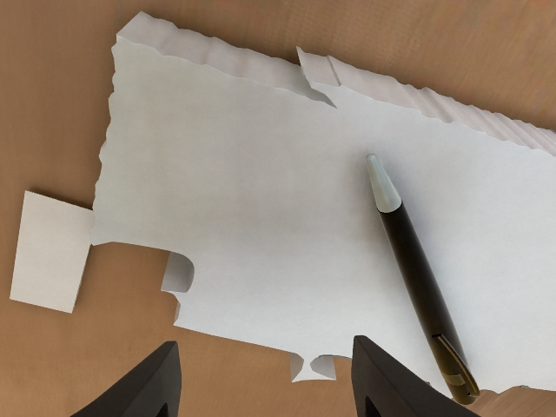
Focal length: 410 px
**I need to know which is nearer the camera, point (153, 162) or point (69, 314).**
It's point (153, 162).

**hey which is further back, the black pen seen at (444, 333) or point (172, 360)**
The black pen seen at (444, 333) lies farther out.

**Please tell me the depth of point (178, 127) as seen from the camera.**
Roughly 11.6 centimetres from the viewpoint.

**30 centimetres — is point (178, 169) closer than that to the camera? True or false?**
True.

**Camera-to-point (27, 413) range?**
That's 25.8 centimetres.

